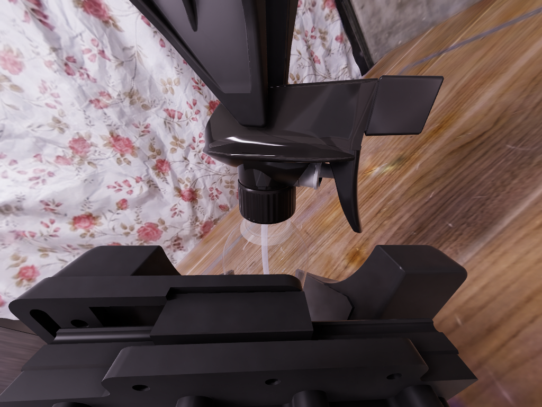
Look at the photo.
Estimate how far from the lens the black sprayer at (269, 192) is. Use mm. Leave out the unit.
74
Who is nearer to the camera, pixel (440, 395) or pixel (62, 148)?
pixel (440, 395)
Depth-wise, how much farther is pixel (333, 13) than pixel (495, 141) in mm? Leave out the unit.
430
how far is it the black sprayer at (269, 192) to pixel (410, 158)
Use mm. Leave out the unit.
291
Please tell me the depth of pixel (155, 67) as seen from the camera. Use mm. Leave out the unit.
506
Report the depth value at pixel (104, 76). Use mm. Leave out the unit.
467
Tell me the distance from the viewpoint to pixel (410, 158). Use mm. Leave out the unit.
253
